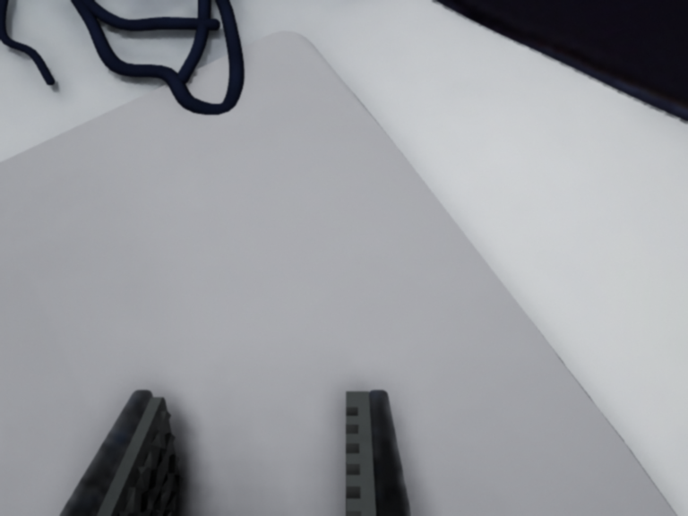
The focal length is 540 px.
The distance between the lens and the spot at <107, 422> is 108 millimeters.
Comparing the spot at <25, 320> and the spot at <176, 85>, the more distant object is the spot at <176, 85>.
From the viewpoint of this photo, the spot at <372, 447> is 83 millimeters away.
